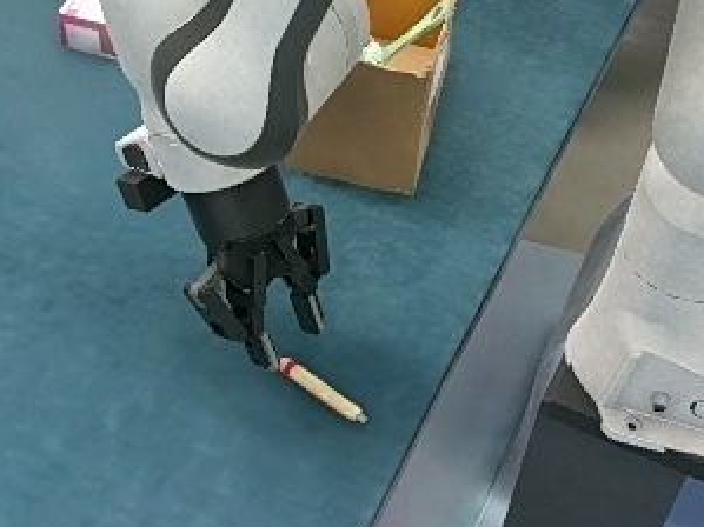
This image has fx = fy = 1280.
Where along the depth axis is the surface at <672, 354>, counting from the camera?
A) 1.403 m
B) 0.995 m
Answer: B
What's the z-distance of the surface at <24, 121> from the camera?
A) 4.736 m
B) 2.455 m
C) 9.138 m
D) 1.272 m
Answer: D
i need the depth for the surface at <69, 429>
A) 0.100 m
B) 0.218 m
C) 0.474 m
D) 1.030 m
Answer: D
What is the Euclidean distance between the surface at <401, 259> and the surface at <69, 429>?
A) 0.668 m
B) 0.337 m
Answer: B
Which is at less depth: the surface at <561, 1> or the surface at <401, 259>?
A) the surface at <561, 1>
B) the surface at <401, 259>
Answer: B
